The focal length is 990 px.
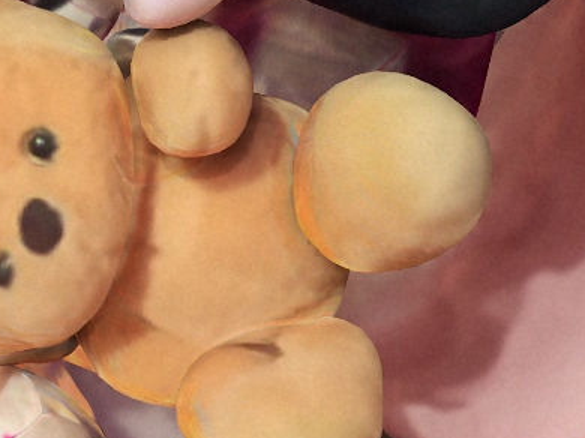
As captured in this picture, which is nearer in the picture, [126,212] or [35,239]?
[35,239]

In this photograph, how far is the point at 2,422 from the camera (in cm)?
37.2

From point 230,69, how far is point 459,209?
8.9 cm

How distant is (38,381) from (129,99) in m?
0.148

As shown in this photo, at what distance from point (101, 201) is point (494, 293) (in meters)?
0.362

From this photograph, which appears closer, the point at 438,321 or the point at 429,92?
the point at 429,92

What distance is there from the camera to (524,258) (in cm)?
63.3

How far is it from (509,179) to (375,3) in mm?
386

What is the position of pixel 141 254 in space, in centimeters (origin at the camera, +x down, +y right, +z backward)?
(1.3, -5.4, -35.6)

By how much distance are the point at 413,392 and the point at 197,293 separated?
0.960 feet

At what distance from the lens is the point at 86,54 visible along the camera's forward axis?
0.350 meters

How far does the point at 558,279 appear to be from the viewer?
59.4cm

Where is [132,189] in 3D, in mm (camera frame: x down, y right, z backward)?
(-11, -57, -355)

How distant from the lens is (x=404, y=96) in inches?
12.96

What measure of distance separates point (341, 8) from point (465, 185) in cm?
7.4

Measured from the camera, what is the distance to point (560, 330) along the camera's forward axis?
571mm

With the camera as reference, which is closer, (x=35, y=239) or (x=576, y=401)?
(x=35, y=239)

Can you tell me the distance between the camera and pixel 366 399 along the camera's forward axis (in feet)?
1.197

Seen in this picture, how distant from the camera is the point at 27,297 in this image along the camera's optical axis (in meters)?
0.340

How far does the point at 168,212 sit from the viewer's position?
355 mm

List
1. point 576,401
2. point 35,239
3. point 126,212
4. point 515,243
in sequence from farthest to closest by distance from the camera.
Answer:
point 515,243 > point 576,401 > point 126,212 > point 35,239

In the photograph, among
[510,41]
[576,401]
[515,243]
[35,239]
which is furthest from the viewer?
[510,41]

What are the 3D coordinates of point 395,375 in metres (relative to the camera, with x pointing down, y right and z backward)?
(0.102, 0.067, -0.646)
